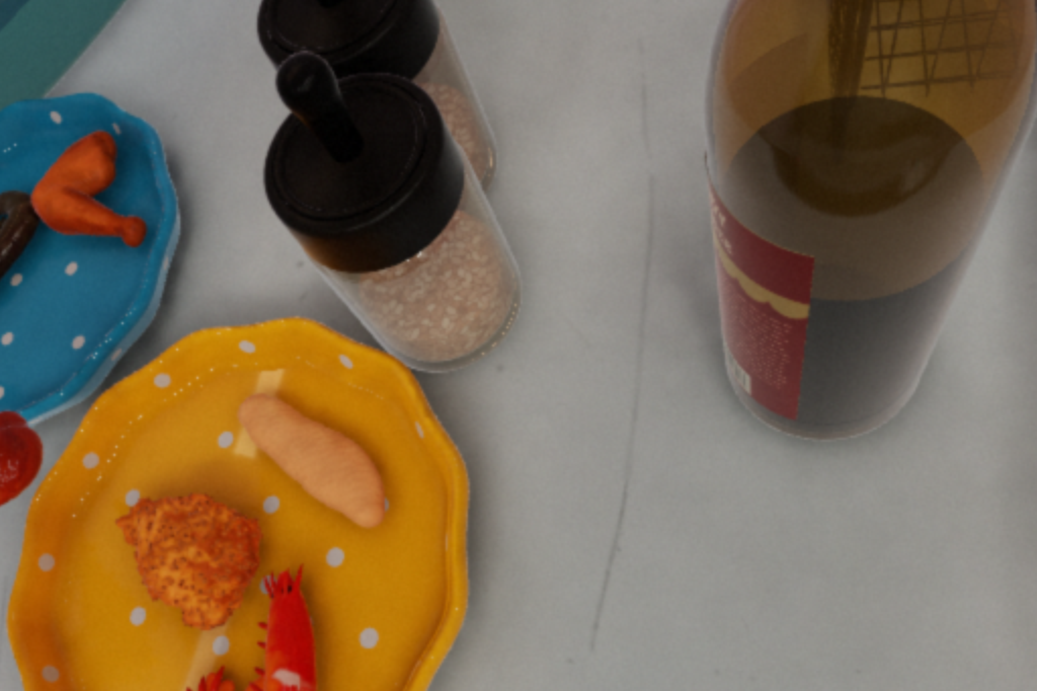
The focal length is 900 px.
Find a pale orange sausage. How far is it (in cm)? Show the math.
Position in the image: (296, 444)
Edge pixels: (297, 481), (334, 431)
Apparent size = sqrt((334 - 297)**2 + (481 - 431)**2) = 62 px
Physical size ~ 2.4 cm
Depth = focal length * physical size / apparent size = 900 * 2.4 / 62 = 34.8 cm
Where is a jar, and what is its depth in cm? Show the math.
Position in the image: (452, 319)
Edge pixels: (364, 324), (500, 229)
Apparent size = sqrt((500 - 364)**2 + (324 - 229)**2) = 166 px
Physical size ~ 6.0 cm
Depth = focal length * physical size / apparent size = 900 * 6.0 / 166 = 32.5 cm
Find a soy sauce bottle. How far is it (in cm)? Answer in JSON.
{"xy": [815, 173], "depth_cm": 17.5}
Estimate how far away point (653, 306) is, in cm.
34.6
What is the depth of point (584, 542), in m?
0.321
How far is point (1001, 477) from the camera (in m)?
0.285
